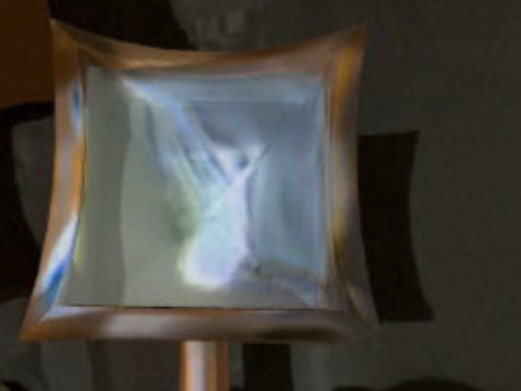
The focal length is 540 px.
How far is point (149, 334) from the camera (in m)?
0.153
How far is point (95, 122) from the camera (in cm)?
17.6
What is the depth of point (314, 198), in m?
0.172
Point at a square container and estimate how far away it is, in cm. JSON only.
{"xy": [250, 192], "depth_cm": 18.9}
